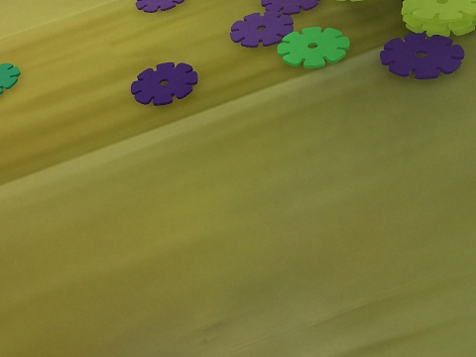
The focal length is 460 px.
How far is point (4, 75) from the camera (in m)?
0.254
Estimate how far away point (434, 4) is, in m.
0.209
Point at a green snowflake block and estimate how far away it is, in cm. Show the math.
Pixel: (297, 51)
Opposite edges: (277, 47), (349, 47)
Span in the image = 349 - 277 = 72 px
Actual span ≈ 3.2 cm
Distance from the camera = focal length × actual span / span in the image = 460 × 3.2 / 72 = 20.4 cm
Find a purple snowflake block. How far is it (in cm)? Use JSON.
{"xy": [434, 60], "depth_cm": 19.2}
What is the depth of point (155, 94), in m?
0.214
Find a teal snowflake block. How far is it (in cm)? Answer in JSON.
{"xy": [9, 75], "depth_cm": 25.2}
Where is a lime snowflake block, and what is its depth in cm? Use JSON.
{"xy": [434, 30], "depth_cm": 20.4}
